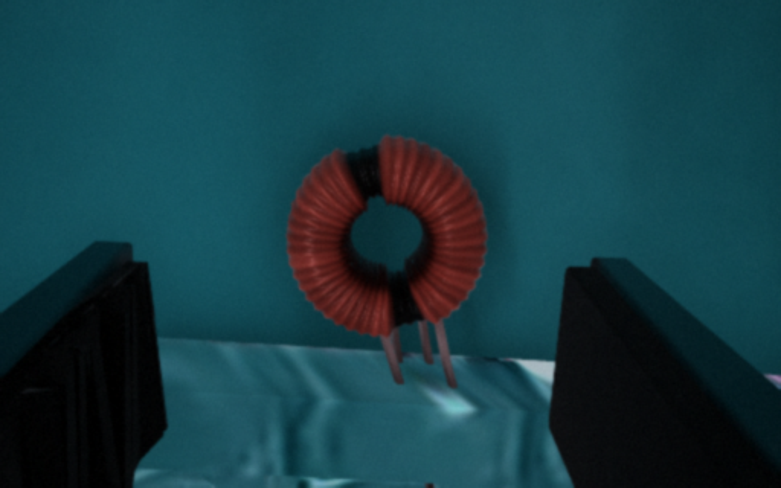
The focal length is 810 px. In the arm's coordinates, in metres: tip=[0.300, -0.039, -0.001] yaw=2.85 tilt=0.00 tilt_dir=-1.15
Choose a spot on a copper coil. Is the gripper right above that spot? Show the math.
Copper coil: at (313, 240)
Where the gripper would land: (362, 247)
Error right in the picture ≈ -0.006 m
Error up in the picture ≈ 0.006 m
Picture right, in the arm's axes = (cos(yaw), sin(yaw)) = (cos(2.85), sin(2.85)) = (-0.958, 0.287)
Picture up, in the arm's axes = (-sin(yaw), cos(yaw)) = (-0.287, -0.958)
Move = error right × picture right + error up × picture up = -0.006 × (-0.958, 0.287) + 0.006 × (-0.287, -0.958) = (0.004, -0.007) m
Target = tip + move = (0.300, -0.039) + (0.004, -0.007) = (0.304, -0.046) m
Distance to move = √(0.004² + (-0.007)²) = 0.008 m
Lined up (within 0.02 m)? 0.008 < 0.02, so yes
